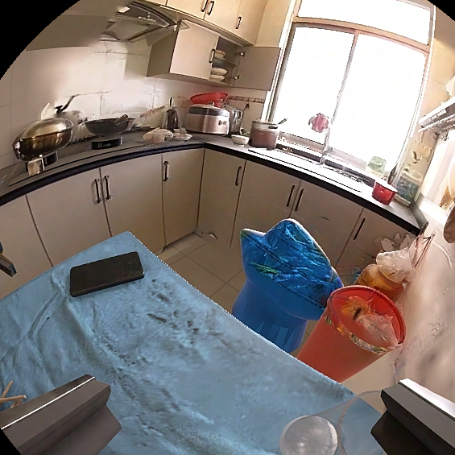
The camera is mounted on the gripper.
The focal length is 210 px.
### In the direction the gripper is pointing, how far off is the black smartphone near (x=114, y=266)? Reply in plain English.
Close to 299 millimeters.

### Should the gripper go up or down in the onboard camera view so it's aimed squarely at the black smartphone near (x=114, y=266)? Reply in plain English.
Looks like up.

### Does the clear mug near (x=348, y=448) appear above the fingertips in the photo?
No.

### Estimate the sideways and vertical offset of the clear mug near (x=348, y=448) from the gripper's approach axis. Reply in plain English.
Shift 124 millimeters right and 181 millimeters down.

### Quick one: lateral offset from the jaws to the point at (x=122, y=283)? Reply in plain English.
Roughly 248 millimeters left.

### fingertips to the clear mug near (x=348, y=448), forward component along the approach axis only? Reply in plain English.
The clear mug near (x=348, y=448) is 122 millimeters ahead.

